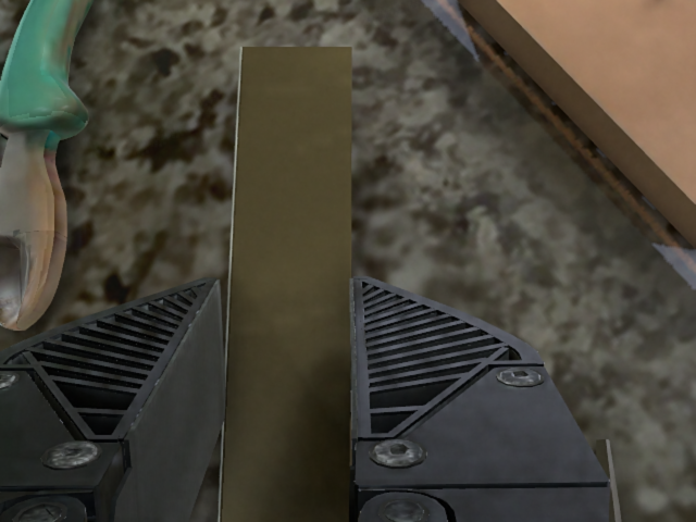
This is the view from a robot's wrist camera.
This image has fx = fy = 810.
How far is the spot at pixel (74, 237) located from the spot at pixel (249, 89)? Use inches. Round it. Spell it out.
Answer:
three inches
Which is farther from the spot the photo was taken from, the spot at pixel (74, 237) or the spot at pixel (74, 389)?
Answer:
the spot at pixel (74, 237)
does the spot at pixel (249, 89) sit closer to the lens than the spot at pixel (587, 241) does
Answer:
yes
Which is the more faraway one, the spot at pixel (32, 373) or the spot at pixel (484, 440)?
Answer:
the spot at pixel (32, 373)
What distance separates the spot at pixel (506, 240) from the camera? Use inches. Round it. Spell it out.
Answer:
eight inches
I'm wondering how far the spot at pixel (484, 440) is from the spot at pixel (587, 241). Use inches. Round it. Spell it out.
Answer:
five inches
